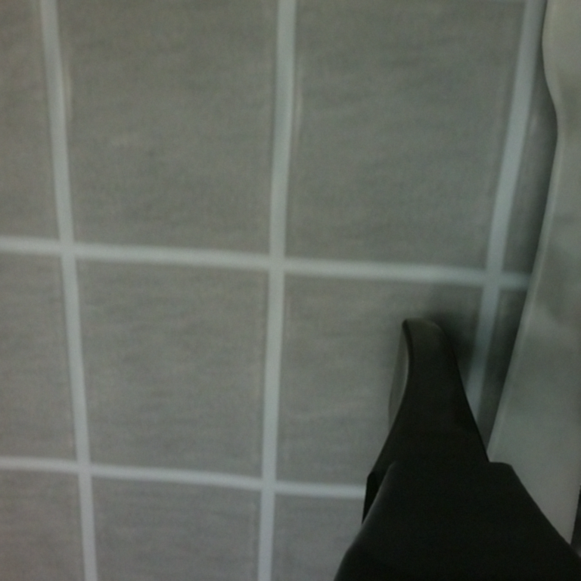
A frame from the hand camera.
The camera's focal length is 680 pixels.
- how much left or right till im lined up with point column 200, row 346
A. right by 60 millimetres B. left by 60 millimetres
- B
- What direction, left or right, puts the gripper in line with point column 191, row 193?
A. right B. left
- B
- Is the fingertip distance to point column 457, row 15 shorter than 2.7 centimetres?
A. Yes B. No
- B
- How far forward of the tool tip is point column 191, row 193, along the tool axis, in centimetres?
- 1.3 centimetres.
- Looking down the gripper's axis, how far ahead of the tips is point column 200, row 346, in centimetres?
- 0.7 centimetres.
